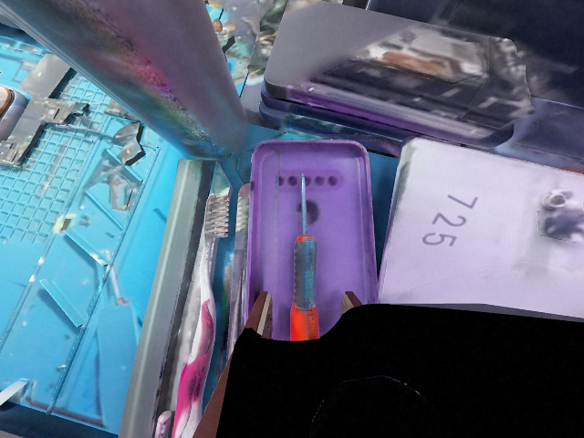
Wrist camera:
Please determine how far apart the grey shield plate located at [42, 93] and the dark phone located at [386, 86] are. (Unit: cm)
I'd say 24.4 centimeters.
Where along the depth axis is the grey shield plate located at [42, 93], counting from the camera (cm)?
I'd say 12.7 centimeters.
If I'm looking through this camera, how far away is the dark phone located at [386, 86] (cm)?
Around 9.7 centimeters.
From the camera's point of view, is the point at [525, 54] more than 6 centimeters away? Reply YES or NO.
YES
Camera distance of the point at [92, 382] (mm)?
That's 101 millimeters.
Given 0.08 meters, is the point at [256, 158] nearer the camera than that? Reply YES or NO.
NO
